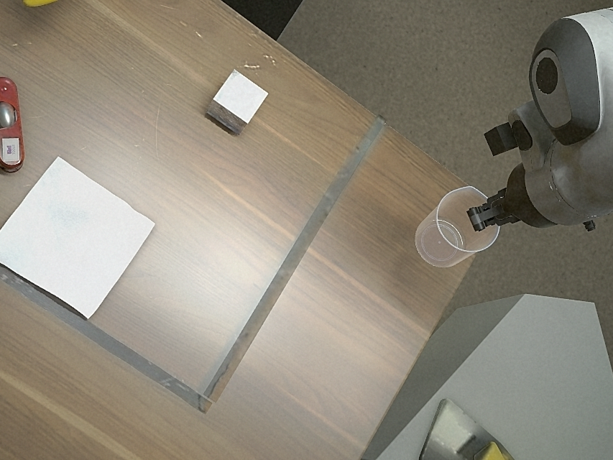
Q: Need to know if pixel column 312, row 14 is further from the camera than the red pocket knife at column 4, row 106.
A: yes
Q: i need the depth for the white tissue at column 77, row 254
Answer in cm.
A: 101.4cm
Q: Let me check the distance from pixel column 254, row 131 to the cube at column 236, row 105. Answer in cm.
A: 6.4cm
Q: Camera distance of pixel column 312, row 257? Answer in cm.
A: 110.7cm
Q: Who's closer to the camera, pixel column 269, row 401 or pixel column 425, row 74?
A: pixel column 269, row 401
